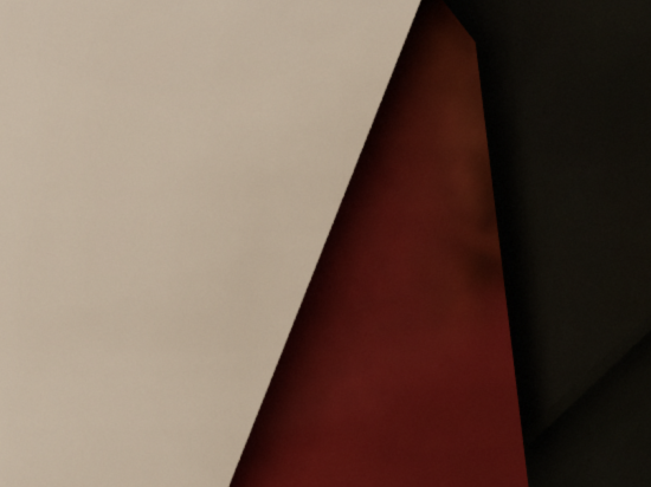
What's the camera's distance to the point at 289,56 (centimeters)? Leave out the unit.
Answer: 13
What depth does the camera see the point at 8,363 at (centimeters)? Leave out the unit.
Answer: 14
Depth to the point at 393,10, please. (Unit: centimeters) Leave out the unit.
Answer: 13
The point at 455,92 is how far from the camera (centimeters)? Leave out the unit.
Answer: 14
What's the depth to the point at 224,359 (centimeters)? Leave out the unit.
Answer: 13
